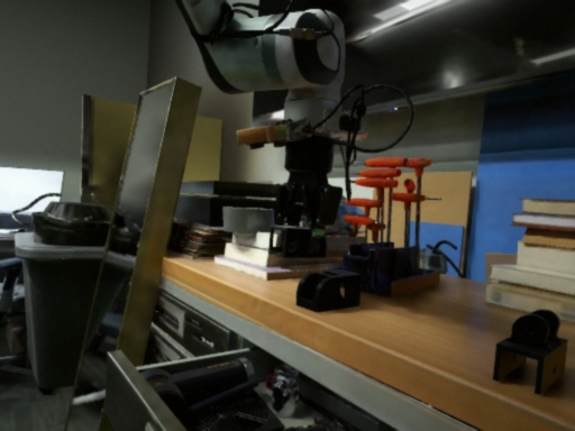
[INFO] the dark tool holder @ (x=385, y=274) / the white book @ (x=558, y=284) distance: 25 cm
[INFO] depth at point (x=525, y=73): 94 cm
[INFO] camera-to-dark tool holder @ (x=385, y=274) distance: 72 cm
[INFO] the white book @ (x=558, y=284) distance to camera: 57 cm
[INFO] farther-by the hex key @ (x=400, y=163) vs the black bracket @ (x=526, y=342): 48 cm
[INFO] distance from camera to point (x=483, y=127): 120 cm
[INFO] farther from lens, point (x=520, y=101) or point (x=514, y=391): point (x=520, y=101)
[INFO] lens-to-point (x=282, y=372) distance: 57 cm
